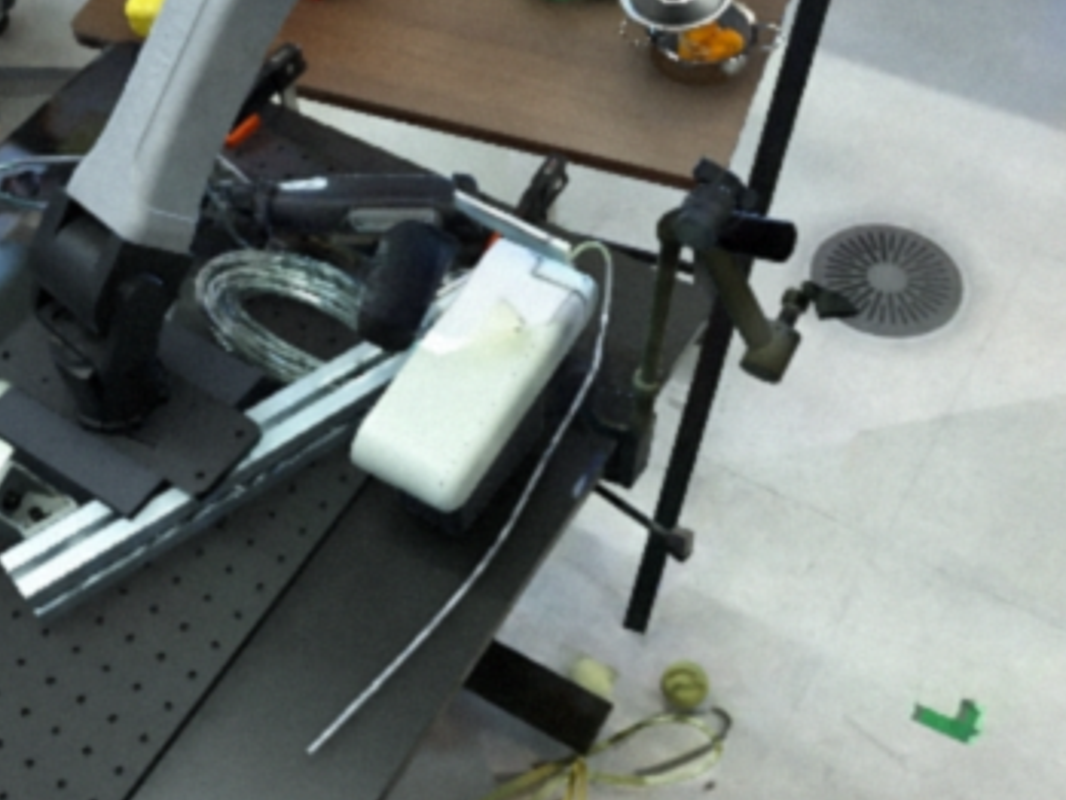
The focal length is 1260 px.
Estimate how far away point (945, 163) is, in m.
2.054
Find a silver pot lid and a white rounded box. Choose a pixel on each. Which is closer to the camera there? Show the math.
Silver pot lid: pixel (670, 10), depth ≈ 107.6 cm
White rounded box: pixel (502, 367), depth ≈ 78.3 cm
Comparison: 78.3 < 107.6
Closer: white rounded box
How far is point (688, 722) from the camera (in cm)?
157.5
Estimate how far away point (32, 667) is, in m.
0.815
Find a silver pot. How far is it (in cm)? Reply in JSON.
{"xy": [716, 71], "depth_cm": 110.5}
